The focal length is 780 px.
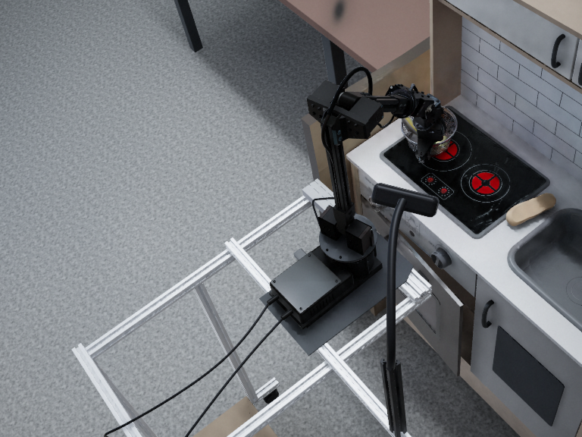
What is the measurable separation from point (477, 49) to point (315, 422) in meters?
1.012

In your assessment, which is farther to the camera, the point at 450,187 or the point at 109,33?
the point at 109,33

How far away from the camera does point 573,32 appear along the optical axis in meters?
1.096

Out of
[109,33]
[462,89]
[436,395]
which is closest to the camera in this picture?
[462,89]

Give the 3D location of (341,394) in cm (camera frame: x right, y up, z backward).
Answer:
(13.0, -45.1, -201.6)

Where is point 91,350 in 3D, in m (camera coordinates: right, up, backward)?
(-0.365, -0.242, -1.433)

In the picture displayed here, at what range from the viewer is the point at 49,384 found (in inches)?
85.14

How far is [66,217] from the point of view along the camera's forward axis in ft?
8.203

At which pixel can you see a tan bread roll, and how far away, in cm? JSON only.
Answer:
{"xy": [518, 216], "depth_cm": 141.2}

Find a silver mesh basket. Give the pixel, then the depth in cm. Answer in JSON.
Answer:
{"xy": [437, 148], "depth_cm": 151.3}

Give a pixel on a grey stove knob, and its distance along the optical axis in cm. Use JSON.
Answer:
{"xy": [439, 255], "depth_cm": 146.9}

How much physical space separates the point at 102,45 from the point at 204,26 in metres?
0.393

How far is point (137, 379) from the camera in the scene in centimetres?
212.9

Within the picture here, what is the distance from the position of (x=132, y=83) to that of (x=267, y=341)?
1177mm

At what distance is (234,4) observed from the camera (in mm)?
2981

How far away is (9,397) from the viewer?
2.157 meters

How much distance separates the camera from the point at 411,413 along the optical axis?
1958 millimetres

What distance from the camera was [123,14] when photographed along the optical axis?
10.004ft

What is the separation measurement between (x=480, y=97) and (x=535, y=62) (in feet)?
1.026

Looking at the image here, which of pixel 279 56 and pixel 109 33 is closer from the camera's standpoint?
pixel 279 56
